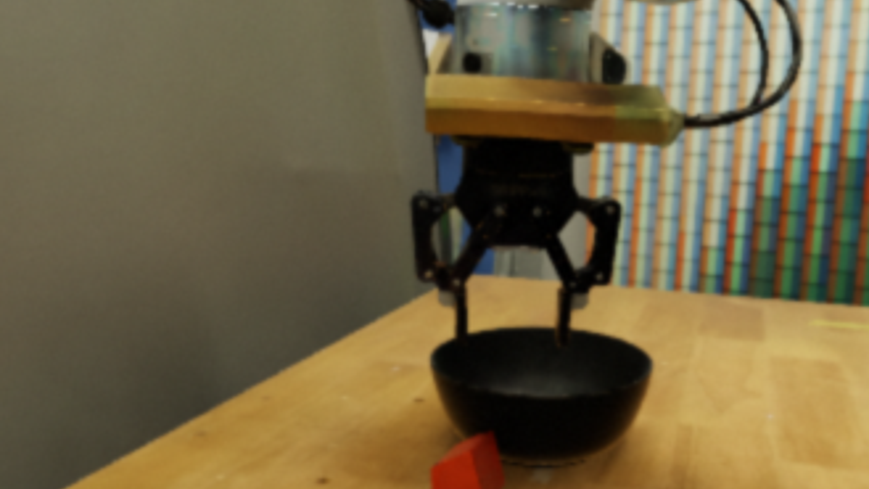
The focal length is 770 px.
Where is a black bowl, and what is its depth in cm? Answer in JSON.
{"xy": [500, 379], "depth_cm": 66.5}
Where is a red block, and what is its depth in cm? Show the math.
Position in the image: (468, 469)
Endpoints: (431, 470), (501, 470)
Size in the image = 501 - 431 = 70 px
Actual size ≈ 4.9 cm
Distance = focal length · actual size / size in the image = 770 · 4.9 / 70 = 53.9 cm
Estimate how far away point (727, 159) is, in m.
1.261
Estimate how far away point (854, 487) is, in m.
0.538
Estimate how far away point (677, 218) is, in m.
1.300
